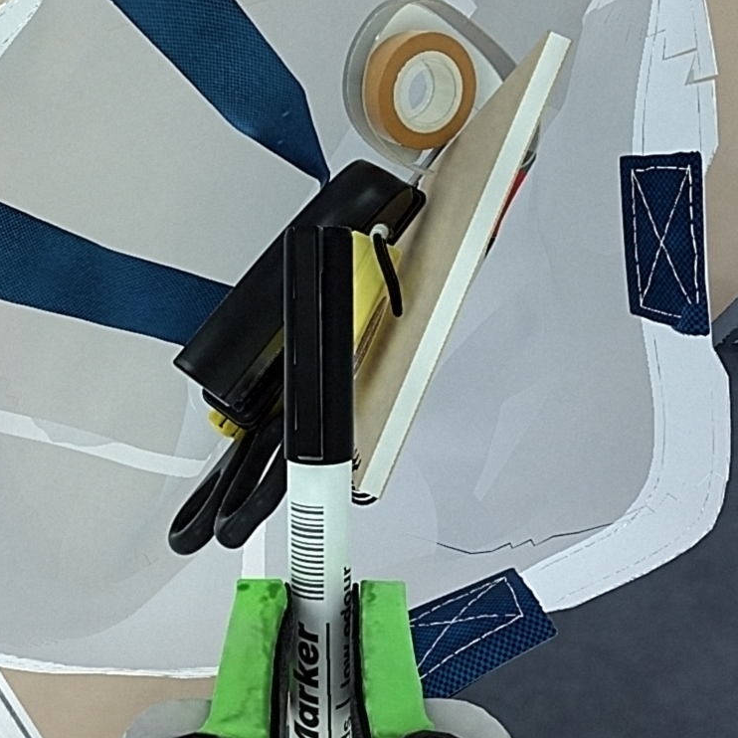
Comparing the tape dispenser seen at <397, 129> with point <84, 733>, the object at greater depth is point <84, 733>.
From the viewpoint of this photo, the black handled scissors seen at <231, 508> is 0.273 m away.
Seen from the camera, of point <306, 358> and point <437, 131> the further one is point <437, 131>.
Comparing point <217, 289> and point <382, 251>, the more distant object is point <217, 289>.
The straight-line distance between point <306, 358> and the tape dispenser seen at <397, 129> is 0.225 m.
